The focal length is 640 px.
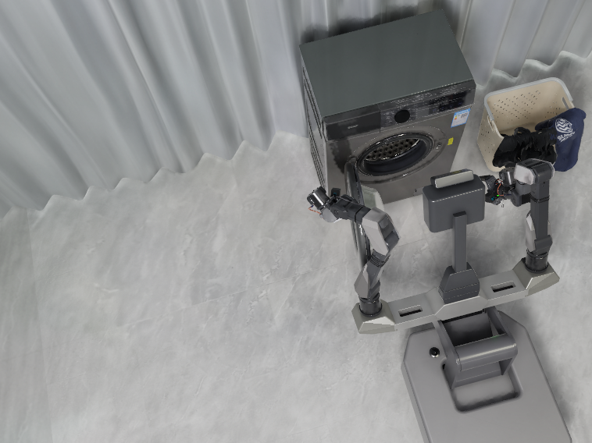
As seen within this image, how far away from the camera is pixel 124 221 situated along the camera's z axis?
326.3 centimetres

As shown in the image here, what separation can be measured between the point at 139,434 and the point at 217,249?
91.5 centimetres

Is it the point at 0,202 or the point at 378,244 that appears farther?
the point at 0,202

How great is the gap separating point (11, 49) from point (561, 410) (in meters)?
2.609

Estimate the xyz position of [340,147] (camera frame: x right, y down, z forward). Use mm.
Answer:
(176, -295, 2574)

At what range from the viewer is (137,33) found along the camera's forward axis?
2411 millimetres

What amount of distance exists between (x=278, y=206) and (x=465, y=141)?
3.319 ft

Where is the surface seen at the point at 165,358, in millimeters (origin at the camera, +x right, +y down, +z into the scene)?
(-596, 629, 2957)

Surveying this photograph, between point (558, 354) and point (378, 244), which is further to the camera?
point (558, 354)

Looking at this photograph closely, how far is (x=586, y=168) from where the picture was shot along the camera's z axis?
3.181 metres

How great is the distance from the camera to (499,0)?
284.3cm

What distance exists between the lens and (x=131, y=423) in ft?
9.345

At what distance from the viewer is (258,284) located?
3069 millimetres

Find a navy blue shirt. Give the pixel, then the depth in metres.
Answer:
(566, 156), 3.084 metres

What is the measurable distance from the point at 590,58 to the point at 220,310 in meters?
2.358

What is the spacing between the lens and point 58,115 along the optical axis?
269.3 centimetres

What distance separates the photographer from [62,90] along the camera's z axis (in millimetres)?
2645

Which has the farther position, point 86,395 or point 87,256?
point 87,256

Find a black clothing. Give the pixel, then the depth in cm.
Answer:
[504,154], 296.4 cm
